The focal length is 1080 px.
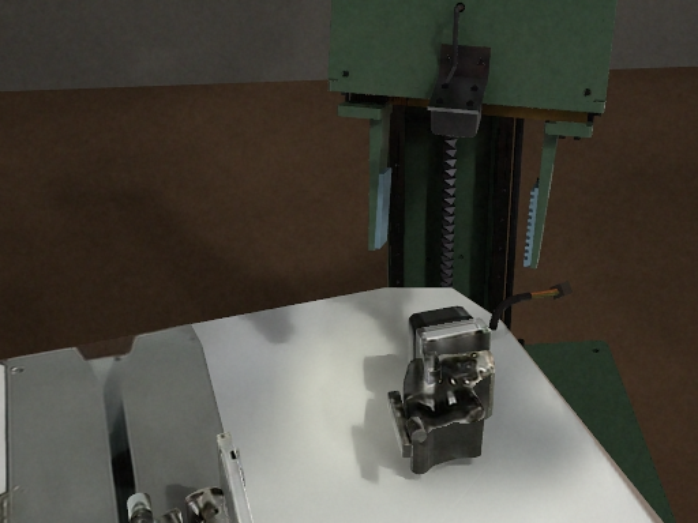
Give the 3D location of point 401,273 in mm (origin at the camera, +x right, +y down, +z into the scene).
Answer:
(62, 14, 1270)

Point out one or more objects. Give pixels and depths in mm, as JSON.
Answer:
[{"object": "silver bracket", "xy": [232, 495], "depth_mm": 547}]

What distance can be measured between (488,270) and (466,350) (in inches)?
25.18

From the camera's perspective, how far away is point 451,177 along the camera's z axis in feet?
3.95

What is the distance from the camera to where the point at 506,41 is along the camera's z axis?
0.58 m

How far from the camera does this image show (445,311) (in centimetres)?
67.7

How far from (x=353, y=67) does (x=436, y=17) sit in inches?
2.14

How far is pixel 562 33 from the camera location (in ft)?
1.88

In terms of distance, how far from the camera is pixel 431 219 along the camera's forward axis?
1273 millimetres

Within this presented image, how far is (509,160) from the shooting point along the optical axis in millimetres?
1189

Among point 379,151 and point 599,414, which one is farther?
point 599,414

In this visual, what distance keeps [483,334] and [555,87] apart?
15.8 cm

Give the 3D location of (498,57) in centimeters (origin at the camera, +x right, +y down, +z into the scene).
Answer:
(8.1, -11.1, 58.5)

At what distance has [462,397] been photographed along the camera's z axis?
634 mm

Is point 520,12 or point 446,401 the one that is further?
point 446,401

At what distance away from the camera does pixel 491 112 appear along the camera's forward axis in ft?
1.96

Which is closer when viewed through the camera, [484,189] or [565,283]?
[565,283]

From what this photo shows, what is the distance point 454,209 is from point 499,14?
2.268 feet
